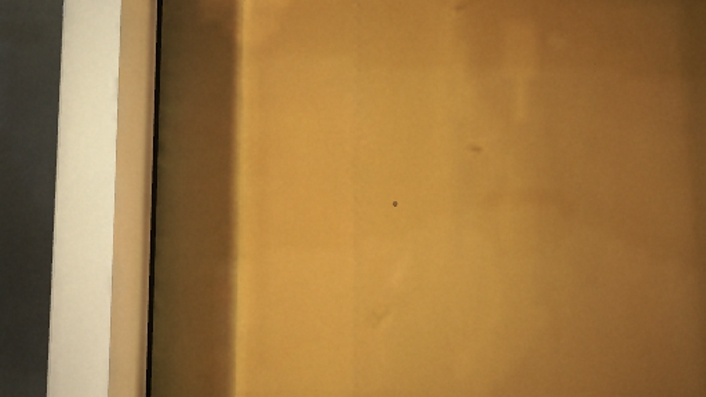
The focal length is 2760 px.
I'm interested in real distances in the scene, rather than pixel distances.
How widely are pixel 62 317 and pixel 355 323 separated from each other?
10.2 cm

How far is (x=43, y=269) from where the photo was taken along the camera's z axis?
3.647 ft

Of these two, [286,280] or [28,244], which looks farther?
[28,244]

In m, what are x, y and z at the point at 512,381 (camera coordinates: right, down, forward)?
(0.035, 0.040, 0.607)

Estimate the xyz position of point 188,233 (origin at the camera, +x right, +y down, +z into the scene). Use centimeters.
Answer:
(-3.7, 0.8, 62.1)

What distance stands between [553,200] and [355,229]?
0.046 metres

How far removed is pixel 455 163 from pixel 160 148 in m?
0.067

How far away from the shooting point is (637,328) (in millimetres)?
612

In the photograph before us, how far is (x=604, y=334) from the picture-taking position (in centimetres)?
61.2

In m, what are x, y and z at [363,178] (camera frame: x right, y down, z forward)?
(0.002, -0.005, 0.626)

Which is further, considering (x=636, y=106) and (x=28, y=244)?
(x=28, y=244)

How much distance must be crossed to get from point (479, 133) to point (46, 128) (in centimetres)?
53.0

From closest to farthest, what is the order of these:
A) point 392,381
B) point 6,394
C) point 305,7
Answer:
point 392,381
point 305,7
point 6,394

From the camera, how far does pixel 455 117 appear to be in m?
0.632

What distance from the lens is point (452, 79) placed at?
0.636m

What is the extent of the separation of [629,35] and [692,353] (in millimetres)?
80

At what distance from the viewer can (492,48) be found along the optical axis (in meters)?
0.640

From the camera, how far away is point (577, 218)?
623mm

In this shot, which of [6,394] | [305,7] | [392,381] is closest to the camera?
[392,381]

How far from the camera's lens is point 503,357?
1.997 ft

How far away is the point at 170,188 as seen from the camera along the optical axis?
0.625 m

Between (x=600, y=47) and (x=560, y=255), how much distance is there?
2.14 inches

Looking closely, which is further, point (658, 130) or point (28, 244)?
point (28, 244)
